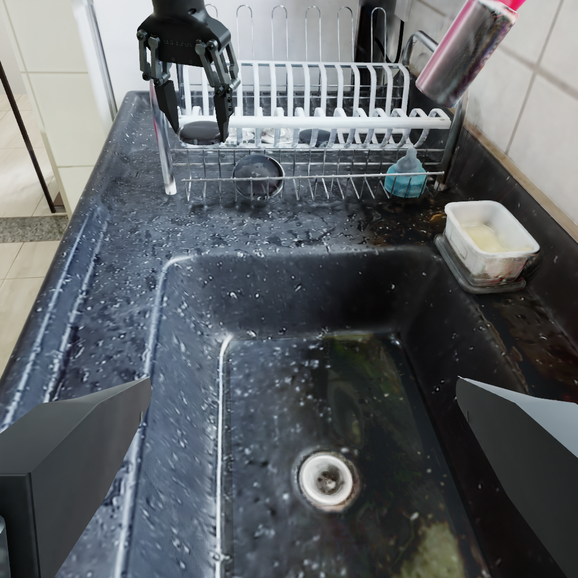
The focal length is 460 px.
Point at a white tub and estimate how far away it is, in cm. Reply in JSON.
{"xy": [490, 224], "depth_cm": 60.2}
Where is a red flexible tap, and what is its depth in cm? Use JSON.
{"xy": [489, 24], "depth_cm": 20.7}
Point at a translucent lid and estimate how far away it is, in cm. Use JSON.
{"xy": [515, 285], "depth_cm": 54.0}
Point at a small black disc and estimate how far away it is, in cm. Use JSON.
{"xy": [206, 135], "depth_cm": 53.3}
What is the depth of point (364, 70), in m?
1.038
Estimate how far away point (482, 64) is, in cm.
22.1
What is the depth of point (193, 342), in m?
0.540
